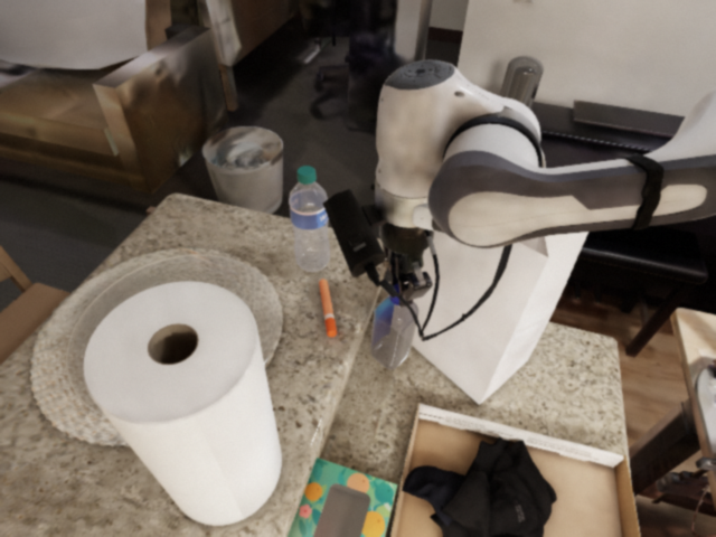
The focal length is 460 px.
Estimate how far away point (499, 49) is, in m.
1.689
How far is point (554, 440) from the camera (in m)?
0.722
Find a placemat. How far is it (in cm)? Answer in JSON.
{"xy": [77, 425], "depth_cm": 62.8}
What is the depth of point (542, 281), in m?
0.690
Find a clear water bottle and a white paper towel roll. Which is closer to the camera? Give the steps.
Clear water bottle: at (312, 250), depth ≈ 80.1 cm
White paper towel roll: at (177, 423), depth ≈ 35.3 cm
Depths: 35.3 < 80.1
Closer: white paper towel roll
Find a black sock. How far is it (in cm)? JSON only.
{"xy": [476, 510], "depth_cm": 62.7}
